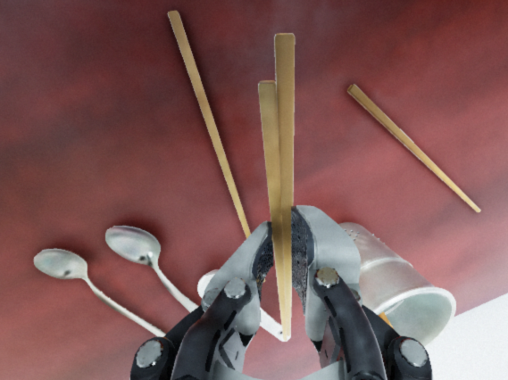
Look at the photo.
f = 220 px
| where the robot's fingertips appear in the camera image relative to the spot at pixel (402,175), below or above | Below |
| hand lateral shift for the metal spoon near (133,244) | 5.4 inches to the left |
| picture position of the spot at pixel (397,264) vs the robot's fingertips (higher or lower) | Lower |
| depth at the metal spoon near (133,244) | 8.1 inches |
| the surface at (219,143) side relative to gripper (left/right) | Left |
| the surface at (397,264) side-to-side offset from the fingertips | 3.6 inches to the right |
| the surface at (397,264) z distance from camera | 6.9 inches |
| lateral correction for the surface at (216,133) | Left |
